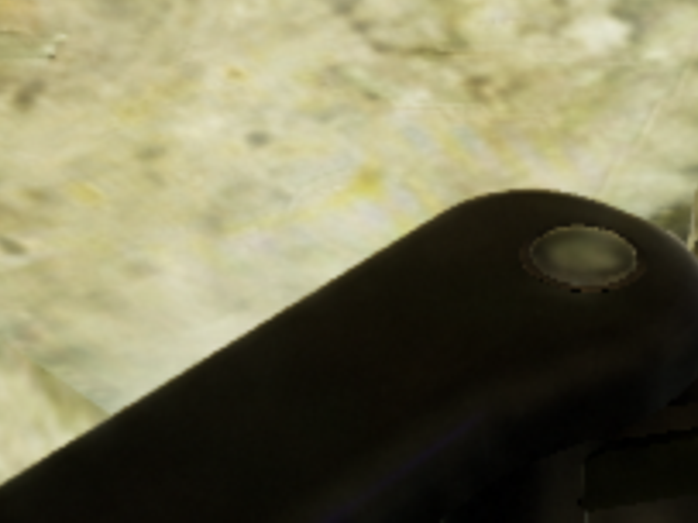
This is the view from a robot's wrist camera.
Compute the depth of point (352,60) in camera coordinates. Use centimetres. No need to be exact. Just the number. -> 44
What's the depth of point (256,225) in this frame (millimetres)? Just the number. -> 472
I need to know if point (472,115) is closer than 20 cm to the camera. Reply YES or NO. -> NO
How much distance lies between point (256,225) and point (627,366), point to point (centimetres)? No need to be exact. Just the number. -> 36
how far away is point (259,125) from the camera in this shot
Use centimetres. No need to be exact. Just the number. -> 45
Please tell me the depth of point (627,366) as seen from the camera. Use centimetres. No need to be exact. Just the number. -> 11
